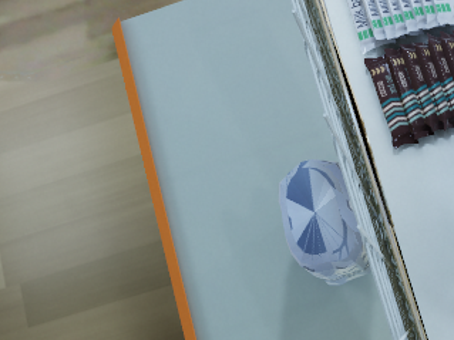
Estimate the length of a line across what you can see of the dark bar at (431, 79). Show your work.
Physical span ≈ 14.0 cm
Edges: (417, 42), (450, 128)
Span in the image = √((450 - 417)² + (128 - 42)²) = 92 px
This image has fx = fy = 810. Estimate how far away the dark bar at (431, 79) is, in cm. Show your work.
Distance = focal length · physical span / span in the image = 810 · 14.0 / 92 = 123.3 cm
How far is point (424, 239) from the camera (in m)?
1.183
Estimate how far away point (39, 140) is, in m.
2.328
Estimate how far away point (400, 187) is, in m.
1.206
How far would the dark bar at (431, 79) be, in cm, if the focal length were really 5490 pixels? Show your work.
Distance = focal length · physical span / span in the image = 5490 · 14.0 / 92 = 835.4 cm
